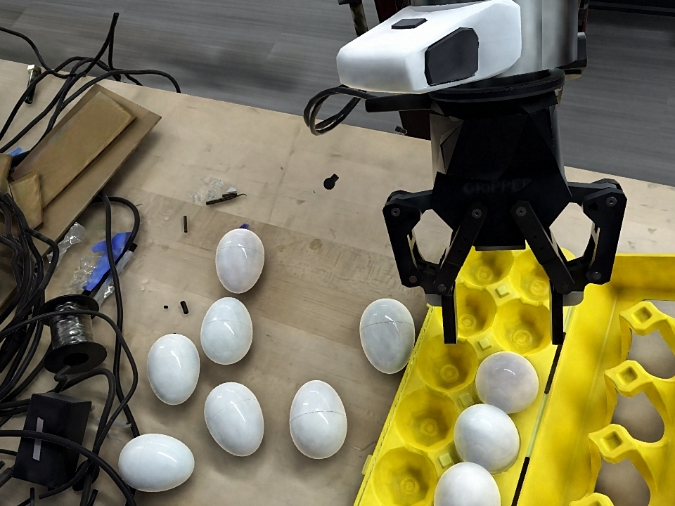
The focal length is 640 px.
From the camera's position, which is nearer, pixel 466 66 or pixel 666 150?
pixel 466 66

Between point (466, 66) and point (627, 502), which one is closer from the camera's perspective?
point (466, 66)

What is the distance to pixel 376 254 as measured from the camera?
1.946ft

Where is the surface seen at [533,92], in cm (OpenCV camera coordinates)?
(10.2, -8.4, 33.2)

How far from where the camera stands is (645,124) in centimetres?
166.6

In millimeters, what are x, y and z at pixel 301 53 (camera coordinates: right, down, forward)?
(-118, -659, 2104)

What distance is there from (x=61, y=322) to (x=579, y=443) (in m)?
0.453

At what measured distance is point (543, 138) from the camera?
34.5 centimetres

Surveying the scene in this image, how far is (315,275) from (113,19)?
416mm

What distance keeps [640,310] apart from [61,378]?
0.483 m

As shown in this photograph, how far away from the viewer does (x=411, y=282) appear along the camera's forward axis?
0.412 metres

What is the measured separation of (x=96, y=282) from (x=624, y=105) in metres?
1.535

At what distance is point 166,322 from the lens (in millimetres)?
613

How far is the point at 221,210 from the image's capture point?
66.3 cm

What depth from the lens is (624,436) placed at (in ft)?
1.370

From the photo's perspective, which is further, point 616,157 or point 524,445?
point 616,157

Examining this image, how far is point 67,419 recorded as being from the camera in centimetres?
53.5
